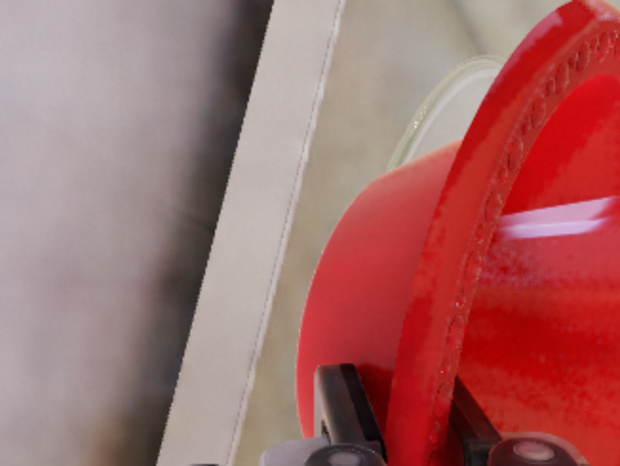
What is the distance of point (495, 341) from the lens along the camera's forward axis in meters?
0.252

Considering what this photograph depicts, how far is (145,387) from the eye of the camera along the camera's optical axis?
36.5cm

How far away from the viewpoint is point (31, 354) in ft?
0.994

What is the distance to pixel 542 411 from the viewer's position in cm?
24.7

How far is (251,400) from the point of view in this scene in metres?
0.334

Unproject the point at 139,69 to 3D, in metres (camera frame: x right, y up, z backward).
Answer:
(-0.066, 0.062, -0.344)

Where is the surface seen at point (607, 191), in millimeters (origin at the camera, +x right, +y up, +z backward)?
(74, 10, -232)

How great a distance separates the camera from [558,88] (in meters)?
0.159

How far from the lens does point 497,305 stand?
0.824ft

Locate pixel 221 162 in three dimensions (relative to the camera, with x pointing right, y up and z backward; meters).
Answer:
(-0.040, 0.031, -0.402)

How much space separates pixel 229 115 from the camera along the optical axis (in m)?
0.404

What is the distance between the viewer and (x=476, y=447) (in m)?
0.134
